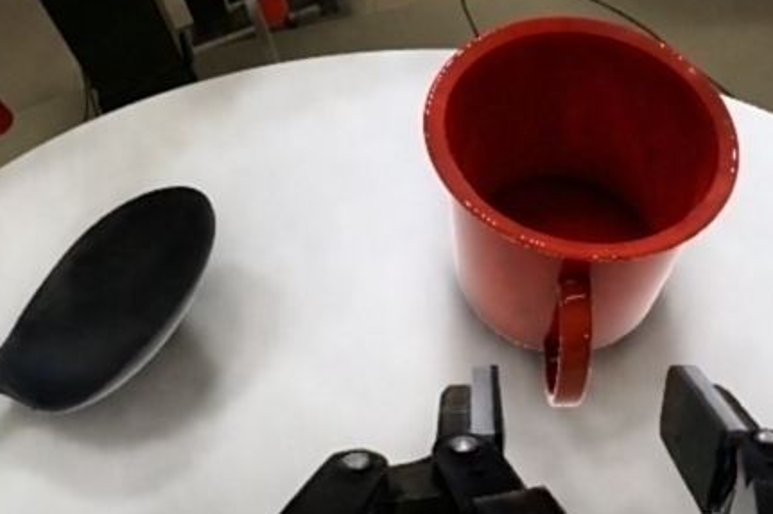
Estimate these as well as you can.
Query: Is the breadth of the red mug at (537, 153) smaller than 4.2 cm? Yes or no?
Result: no
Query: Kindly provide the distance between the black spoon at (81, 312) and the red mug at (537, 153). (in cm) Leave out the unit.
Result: 19.6
